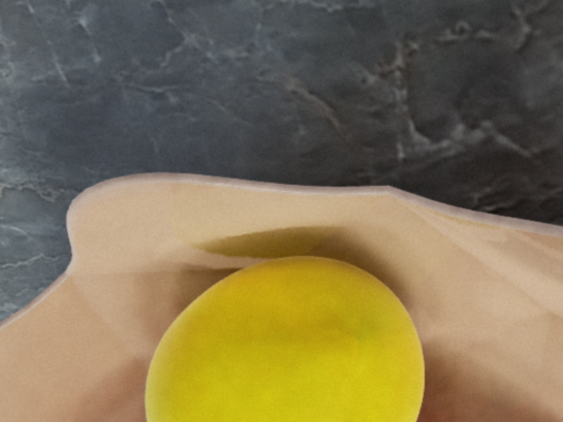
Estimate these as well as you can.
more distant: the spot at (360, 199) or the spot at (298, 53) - The spot at (298, 53).
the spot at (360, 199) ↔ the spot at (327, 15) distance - 63 mm.
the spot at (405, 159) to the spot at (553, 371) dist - 67 mm.
